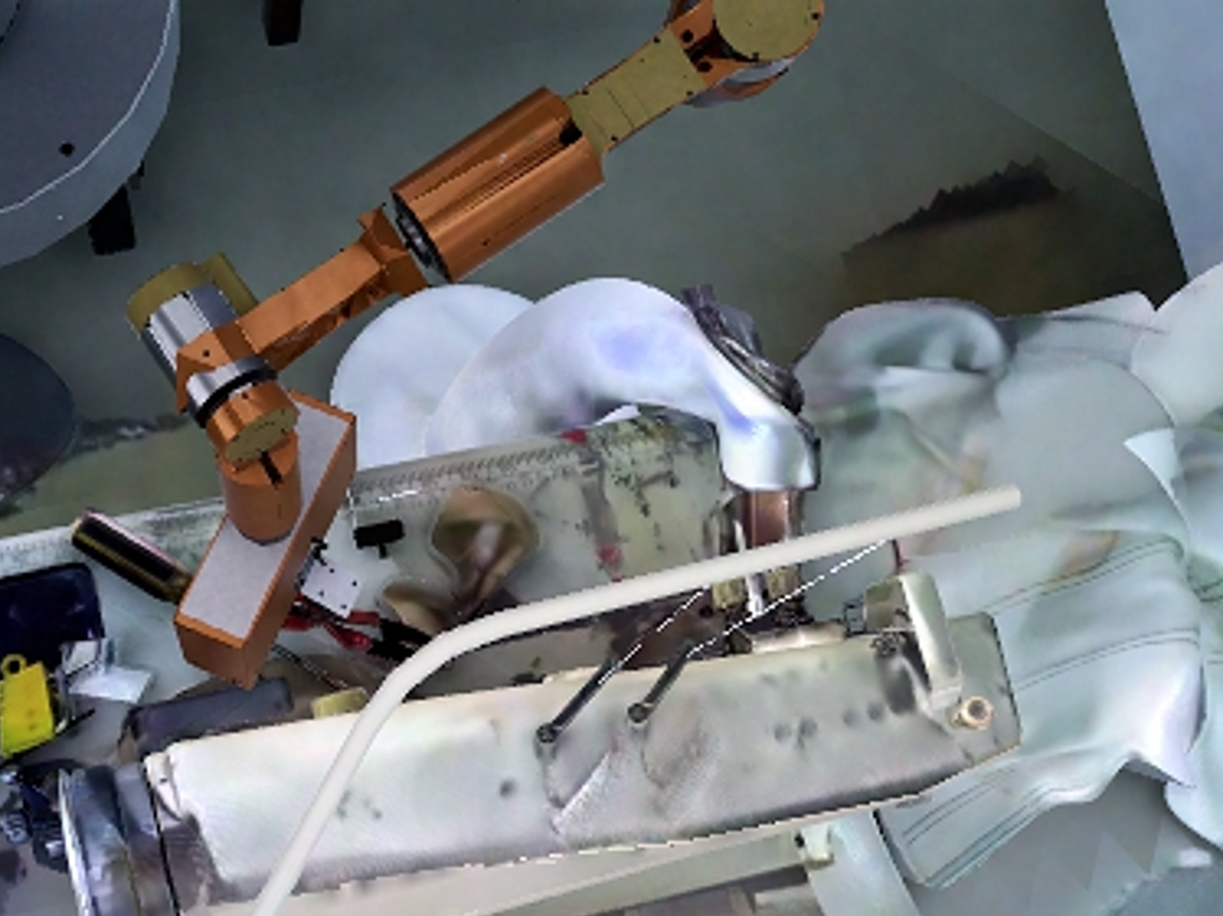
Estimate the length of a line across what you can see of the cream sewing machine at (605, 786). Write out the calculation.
Physical size ~ 19.1 cm
Endpoints: (565, 628), (635, 905)
Size in the image = sqrt((635 - 565)**2 + (905 - 628)**2) = 286 px
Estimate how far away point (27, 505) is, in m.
2.123
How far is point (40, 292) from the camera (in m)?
2.160
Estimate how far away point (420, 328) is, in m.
2.069
